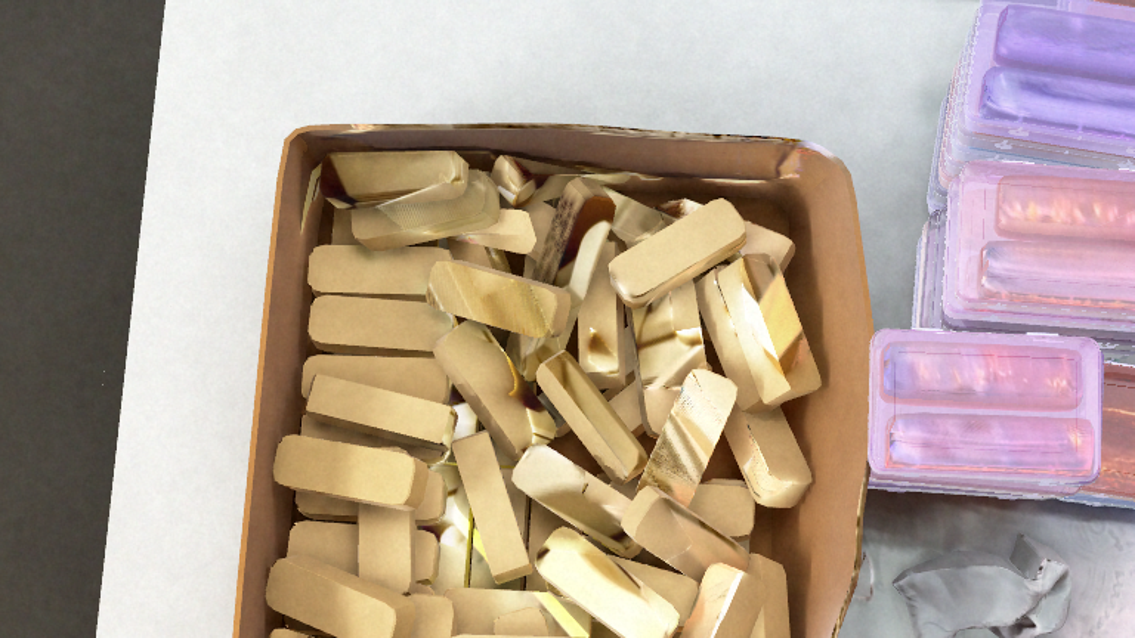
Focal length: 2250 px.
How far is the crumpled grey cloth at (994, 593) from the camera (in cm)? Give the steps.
True size: about 13.0 cm
Endpoints: (910, 618), (1071, 572)
Apparent size = sqrt((1071 - 910)^2 + (618 - 572)^2) = 167 px
Distance from the camera = focal length * true size / apparent size = 2250 * 13.0 / 167 = 175.1 cm
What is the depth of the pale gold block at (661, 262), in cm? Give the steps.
True size: about 11.3 cm
Endpoints: (614, 290), (740, 217)
Apparent size = sqrt((740 - 614)^2 + (290 - 217)^2) = 146 px
Distance from the camera = focal length * true size / apparent size = 2250 * 11.3 / 146 = 174.1 cm
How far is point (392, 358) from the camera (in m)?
1.770
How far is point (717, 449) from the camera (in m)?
1.802
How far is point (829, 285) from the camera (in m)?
1.734
